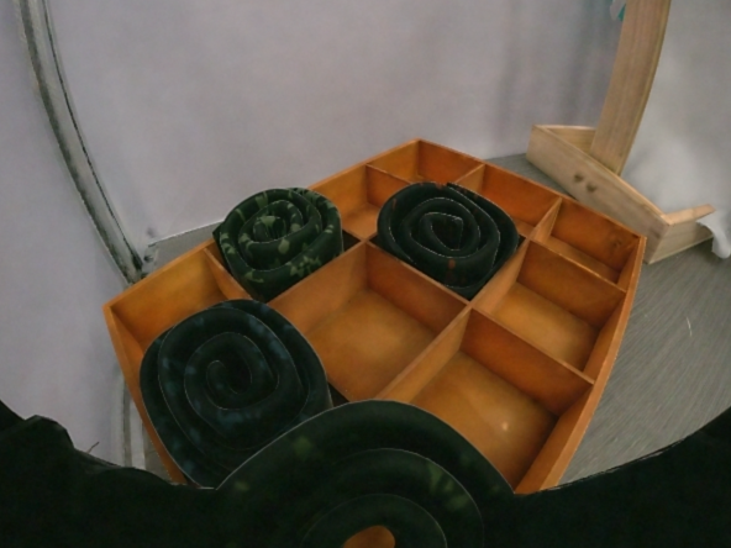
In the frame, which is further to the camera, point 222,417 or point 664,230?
point 664,230

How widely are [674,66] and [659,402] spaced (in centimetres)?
40.9

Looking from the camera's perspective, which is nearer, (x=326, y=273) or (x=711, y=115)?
(x=326, y=273)

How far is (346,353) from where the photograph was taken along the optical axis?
0.21 metres

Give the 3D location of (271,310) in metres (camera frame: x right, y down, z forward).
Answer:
(-0.046, 0.018, 0.160)

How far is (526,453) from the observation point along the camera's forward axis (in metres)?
0.16

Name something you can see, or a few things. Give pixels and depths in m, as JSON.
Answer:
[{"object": "wooden clothes rack", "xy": [571, 153], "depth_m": 0.341}]

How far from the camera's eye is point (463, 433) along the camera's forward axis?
170 millimetres

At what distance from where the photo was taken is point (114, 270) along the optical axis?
30.7 centimetres

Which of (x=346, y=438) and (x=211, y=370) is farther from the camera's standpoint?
(x=211, y=370)

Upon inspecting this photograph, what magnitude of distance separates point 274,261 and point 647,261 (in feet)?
1.16

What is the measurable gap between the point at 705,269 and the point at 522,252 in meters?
0.29

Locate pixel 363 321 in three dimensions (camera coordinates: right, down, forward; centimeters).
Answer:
(-0.1, 3.3, 23.1)

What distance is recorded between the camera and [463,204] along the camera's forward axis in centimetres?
23.6

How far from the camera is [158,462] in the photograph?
0.521ft

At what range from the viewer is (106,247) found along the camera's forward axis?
0.944 feet

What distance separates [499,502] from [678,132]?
0.50 m

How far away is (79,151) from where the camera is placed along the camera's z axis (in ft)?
0.71
